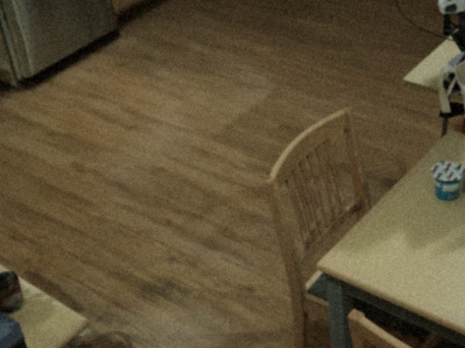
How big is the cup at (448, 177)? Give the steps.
True span ≈ 11.4 cm
Endpoints: (448, 161), (448, 200)
Apparent span = 200 - 161 = 39 px
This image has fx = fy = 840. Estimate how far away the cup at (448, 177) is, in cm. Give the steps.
Depth = focal length · true span / apparent span = 840 · 11.4 / 39 = 245.5 cm
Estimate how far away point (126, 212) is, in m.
3.87
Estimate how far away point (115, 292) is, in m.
3.45
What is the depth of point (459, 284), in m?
2.17
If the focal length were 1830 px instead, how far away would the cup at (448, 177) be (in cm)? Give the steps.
Depth = focal length · true span / apparent span = 1830 · 11.4 / 39 = 534.9 cm
